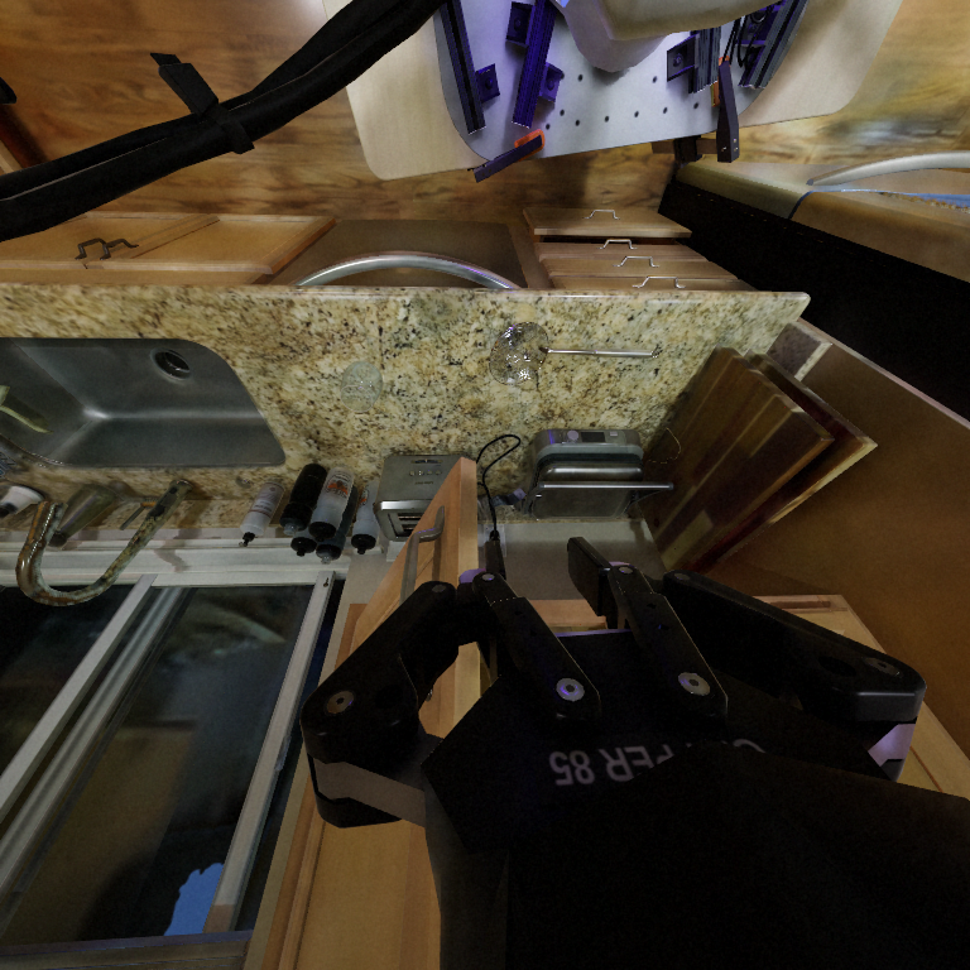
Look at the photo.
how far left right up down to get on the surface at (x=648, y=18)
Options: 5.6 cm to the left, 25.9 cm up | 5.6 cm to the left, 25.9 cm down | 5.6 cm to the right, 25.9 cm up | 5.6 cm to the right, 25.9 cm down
5.6 cm to the right, 25.9 cm up
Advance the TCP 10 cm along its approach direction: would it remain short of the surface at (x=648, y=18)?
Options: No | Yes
No
